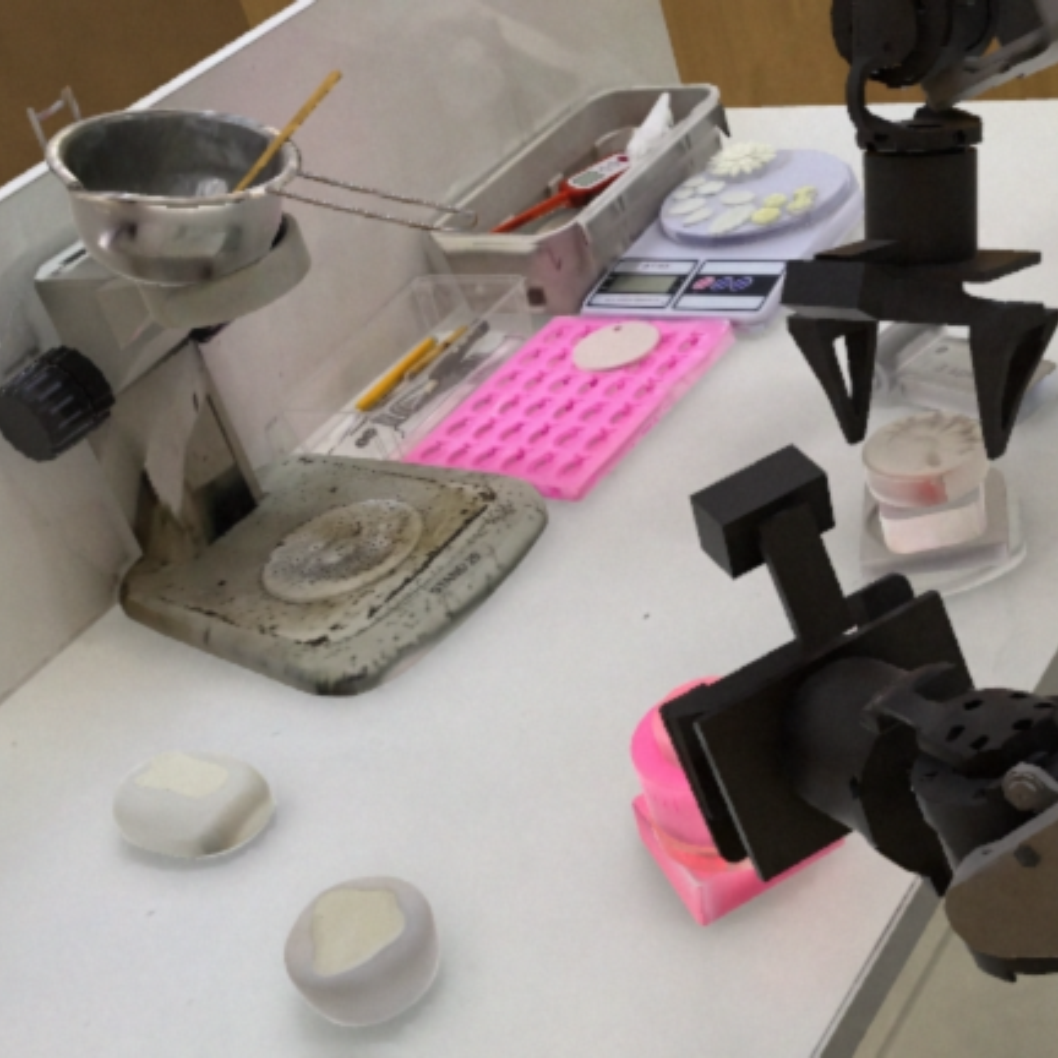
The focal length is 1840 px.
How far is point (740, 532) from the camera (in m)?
0.62
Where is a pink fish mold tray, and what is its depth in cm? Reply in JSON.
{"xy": [535, 397], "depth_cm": 124.5}
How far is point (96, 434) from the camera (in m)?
1.12
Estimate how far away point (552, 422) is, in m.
1.21
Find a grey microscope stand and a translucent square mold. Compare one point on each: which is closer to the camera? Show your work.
Grey microscope stand: pixel (319, 535), depth ≈ 114.3 cm
Translucent square mold: pixel (929, 530), depth ≈ 96.1 cm
Compare the depths: 96.1 < 114.3
Closer: translucent square mold
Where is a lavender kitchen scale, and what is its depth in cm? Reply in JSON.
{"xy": [682, 290], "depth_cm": 130.7}
